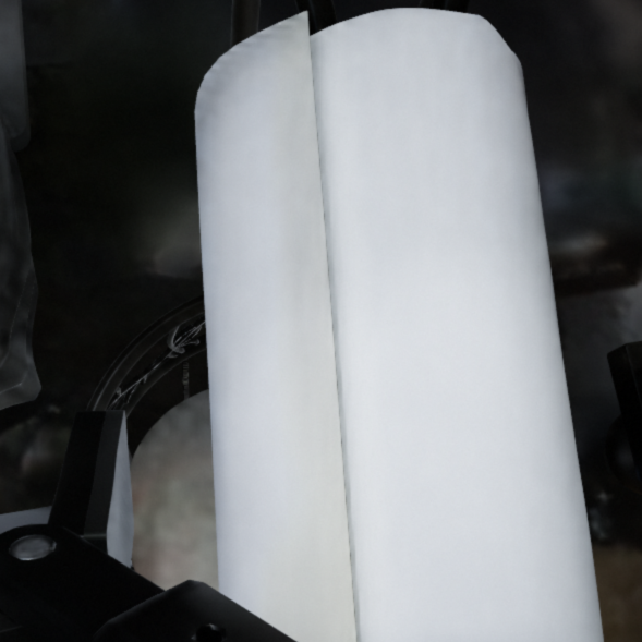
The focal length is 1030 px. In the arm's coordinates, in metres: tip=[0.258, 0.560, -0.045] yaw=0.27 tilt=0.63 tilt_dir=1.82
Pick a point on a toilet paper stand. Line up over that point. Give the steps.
Toilet paper stand: at (158, 367)
Spot straight below the gripper: (374, 434)
Gap right in the image: about -0.045 m
Gap up in the image: about 0.076 m
Image right, in the arm's axes = (cos(yaw), sin(yaw)) = (cos(0.27), sin(0.27)) = (0.964, 0.267)
Image up, in the arm's axes = (-sin(yaw), cos(yaw)) = (-0.267, 0.964)
Move = gap right * image right + gap up * image up = -0.045 * (0.964, 0.267) + 0.076 * (-0.267, 0.964) = (-0.064, 0.061) m
Target = tip + move = (0.258, 0.560) + (-0.064, 0.061) = (0.194, 0.621) m
Distance to move = sqrt((-0.064)^2 + 0.061^2) = 0.088 m
Lined up to begin with (within 0.02 m)? 0.088 >= 0.02, so no
